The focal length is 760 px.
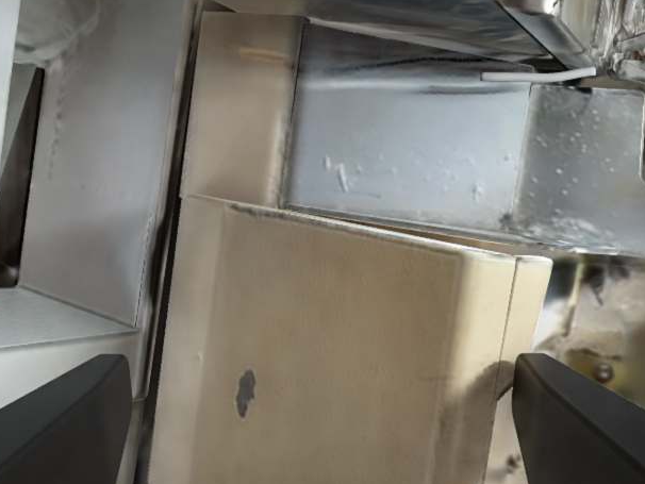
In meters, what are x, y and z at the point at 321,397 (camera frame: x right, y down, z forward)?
(0.000, 0.028, 0.134)

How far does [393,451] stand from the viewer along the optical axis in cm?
12.1

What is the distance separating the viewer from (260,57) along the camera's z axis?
6.68 inches

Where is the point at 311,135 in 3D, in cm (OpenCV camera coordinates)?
(-0.2, -2.3, 16.5)

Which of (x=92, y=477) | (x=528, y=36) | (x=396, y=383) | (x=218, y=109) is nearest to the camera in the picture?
(x=92, y=477)

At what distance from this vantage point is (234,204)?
157mm

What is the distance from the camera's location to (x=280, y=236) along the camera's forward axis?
0.14 metres

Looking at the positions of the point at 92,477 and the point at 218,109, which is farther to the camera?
the point at 218,109

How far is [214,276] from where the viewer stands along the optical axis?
161 millimetres

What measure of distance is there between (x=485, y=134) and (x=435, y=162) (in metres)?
0.01

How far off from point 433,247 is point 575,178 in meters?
0.06

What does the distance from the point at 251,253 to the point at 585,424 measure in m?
0.08

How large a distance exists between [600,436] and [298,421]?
65mm

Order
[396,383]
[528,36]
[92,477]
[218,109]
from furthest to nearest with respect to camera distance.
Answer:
[218,109] → [528,36] → [396,383] → [92,477]

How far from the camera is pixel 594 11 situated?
135 mm

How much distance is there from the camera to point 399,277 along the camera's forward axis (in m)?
0.12

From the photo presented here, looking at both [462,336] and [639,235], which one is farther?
[639,235]

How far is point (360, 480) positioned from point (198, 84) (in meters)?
0.10

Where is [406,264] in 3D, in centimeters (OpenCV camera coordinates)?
(1.3, 0.4, 12.1)

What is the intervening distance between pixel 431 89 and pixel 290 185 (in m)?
0.04

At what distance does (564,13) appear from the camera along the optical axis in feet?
0.38

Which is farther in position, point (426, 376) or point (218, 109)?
point (218, 109)

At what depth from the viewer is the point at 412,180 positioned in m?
0.17
